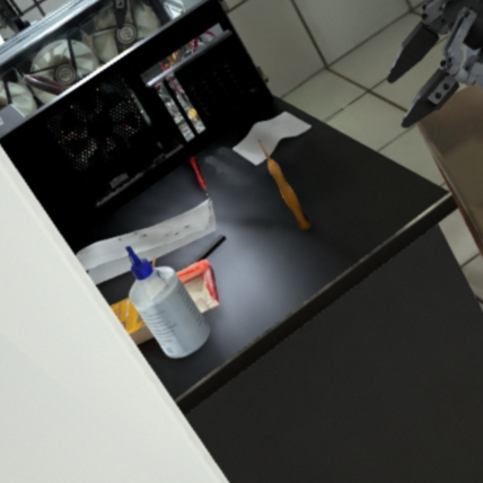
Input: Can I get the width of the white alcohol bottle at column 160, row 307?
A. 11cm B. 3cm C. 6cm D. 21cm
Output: C. 6cm
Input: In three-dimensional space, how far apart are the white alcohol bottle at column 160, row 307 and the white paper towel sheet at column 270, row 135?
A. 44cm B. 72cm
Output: A. 44cm
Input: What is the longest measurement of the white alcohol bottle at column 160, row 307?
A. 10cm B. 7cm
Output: A. 10cm
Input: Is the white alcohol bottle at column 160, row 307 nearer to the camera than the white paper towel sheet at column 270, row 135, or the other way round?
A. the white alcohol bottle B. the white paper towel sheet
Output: A. the white alcohol bottle
